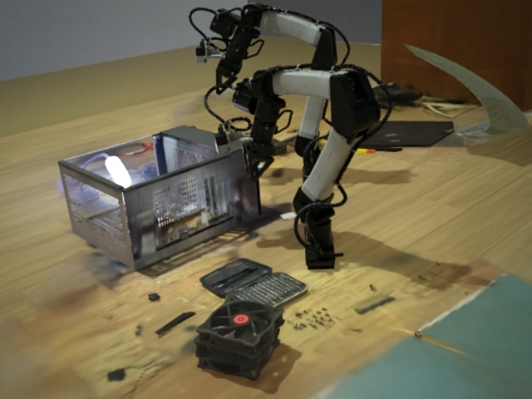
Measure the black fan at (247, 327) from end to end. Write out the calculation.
Real size ~ 12.4 cm
Endpoints: (209, 316), (274, 335)
Apparent size = sqrt((274 - 209)**2 + (335 - 316)**2) = 68 px
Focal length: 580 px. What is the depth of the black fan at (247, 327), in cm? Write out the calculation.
Distance = focal length * real size / apparent size = 580 * 12.4 / 68 = 105.8 cm
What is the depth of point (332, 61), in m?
1.657
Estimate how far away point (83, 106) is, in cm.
311.8
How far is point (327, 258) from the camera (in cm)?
135.9
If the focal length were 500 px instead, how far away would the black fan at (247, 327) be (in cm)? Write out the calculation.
Distance = focal length * real size / apparent size = 500 * 12.4 / 68 = 91.2 cm
